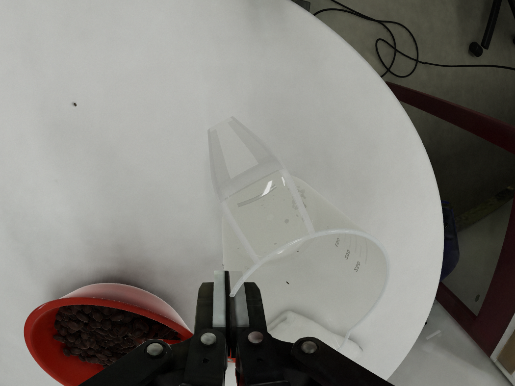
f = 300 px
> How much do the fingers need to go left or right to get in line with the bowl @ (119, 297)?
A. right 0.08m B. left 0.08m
B.
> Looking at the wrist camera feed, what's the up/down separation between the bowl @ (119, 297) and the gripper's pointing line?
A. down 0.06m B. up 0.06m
A.
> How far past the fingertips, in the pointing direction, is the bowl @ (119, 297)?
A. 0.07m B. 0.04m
B.
